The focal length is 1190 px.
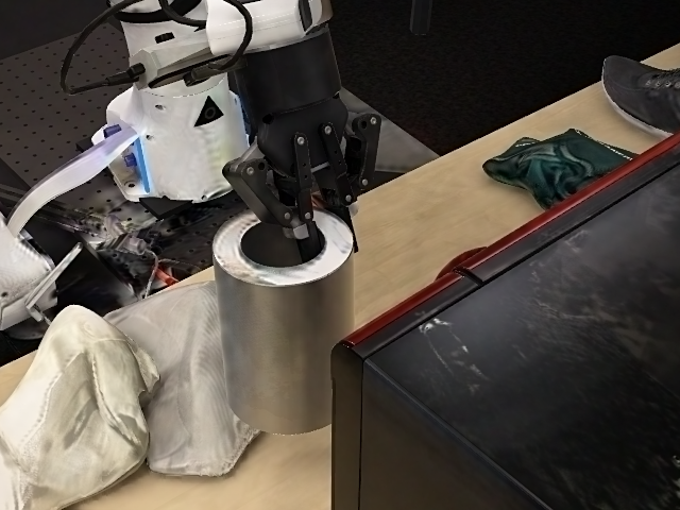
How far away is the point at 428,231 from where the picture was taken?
1.256 meters

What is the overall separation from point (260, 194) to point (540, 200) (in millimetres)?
501

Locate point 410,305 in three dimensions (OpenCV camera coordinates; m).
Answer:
(0.043, 0.031, 0.730)

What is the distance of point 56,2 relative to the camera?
6.317 ft

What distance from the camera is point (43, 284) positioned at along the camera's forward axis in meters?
1.250

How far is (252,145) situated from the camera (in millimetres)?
864

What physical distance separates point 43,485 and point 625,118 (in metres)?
0.803

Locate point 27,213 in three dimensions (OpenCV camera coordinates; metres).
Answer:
(-0.345, -0.046, 1.300)

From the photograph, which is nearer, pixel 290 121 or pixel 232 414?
pixel 290 121

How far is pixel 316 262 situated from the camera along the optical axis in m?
0.863

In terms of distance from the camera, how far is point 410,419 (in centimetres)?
68.1

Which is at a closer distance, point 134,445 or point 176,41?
point 176,41

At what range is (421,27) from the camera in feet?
6.271

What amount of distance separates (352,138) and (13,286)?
499mm

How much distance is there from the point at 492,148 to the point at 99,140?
0.510m

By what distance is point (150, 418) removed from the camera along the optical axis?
103.9cm

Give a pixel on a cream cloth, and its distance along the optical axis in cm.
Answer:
(96, 389), 101.4 cm

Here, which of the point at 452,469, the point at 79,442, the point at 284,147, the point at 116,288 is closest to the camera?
the point at 452,469
